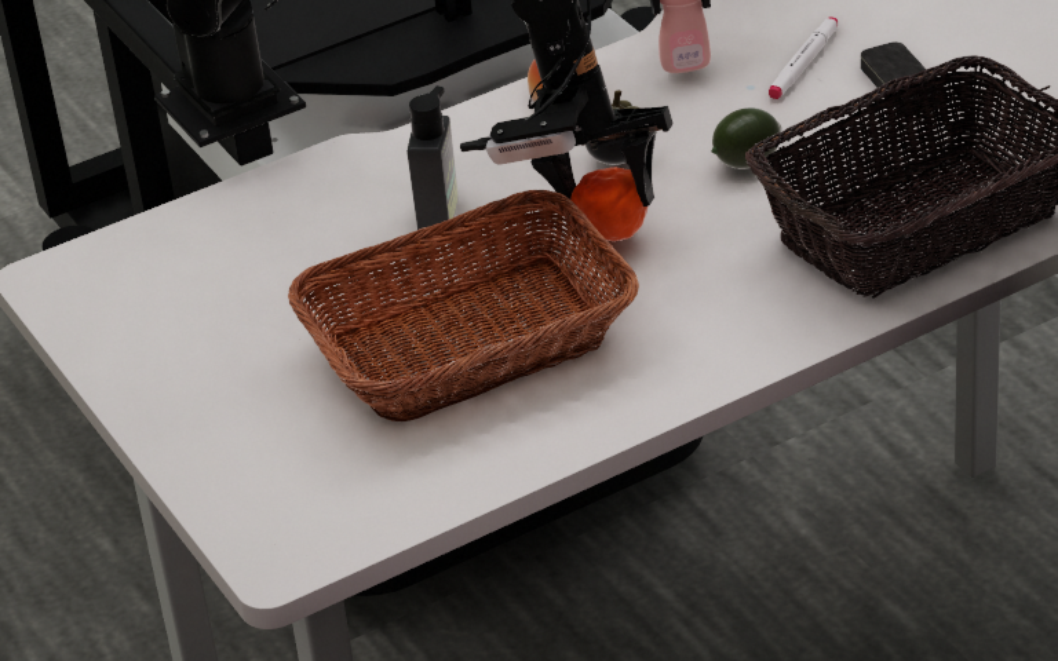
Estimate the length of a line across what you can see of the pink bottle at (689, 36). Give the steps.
True span: about 5.4 cm
Edges: (658, 36), (709, 36)
Span in the image = 709 - 658 = 51 px
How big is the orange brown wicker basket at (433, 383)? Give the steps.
True span: about 29.9 cm
Edges: (325, 357), (612, 247)
Span in the image = sqrt((612 - 325)^2 + (357 - 247)^2) = 307 px
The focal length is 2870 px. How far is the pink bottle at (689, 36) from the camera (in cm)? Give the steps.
Distance = focal length * true span / span in the image = 2870 * 5.4 / 51 = 303.9 cm
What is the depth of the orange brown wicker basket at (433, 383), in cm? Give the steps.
Distance = focal length * true span / span in the image = 2870 * 29.9 / 307 = 279.5 cm
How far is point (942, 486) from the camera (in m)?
3.63
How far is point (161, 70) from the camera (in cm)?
310.9
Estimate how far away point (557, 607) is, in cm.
351.6
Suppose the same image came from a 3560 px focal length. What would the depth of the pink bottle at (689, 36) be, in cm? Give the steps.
Distance = focal length * true span / span in the image = 3560 * 5.4 / 51 = 376.9 cm
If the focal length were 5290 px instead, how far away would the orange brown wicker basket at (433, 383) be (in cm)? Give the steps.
Distance = focal length * true span / span in the image = 5290 * 29.9 / 307 = 515.2 cm
